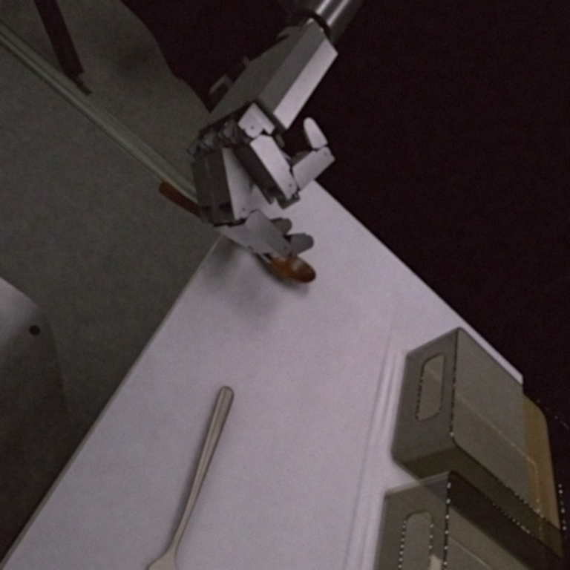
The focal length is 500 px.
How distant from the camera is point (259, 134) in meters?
0.40

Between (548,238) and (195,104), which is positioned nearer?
(548,238)

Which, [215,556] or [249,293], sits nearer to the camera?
[215,556]

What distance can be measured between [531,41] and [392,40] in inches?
13.36

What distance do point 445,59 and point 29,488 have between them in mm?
1326

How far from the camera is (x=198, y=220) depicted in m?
1.47

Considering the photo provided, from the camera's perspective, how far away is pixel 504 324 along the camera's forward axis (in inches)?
71.43

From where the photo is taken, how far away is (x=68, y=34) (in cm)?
134.3

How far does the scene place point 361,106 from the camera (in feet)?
4.76

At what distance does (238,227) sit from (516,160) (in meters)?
1.24

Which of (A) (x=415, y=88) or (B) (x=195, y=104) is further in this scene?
(B) (x=195, y=104)

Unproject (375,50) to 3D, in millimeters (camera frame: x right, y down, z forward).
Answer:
(246, -640, 1370)

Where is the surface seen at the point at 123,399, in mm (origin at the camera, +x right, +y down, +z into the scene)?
(-115, 82, 358)

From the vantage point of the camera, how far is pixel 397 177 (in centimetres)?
156.7

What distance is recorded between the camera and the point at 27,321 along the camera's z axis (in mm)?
576

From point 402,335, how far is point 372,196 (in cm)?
108.4

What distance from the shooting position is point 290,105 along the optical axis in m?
0.40
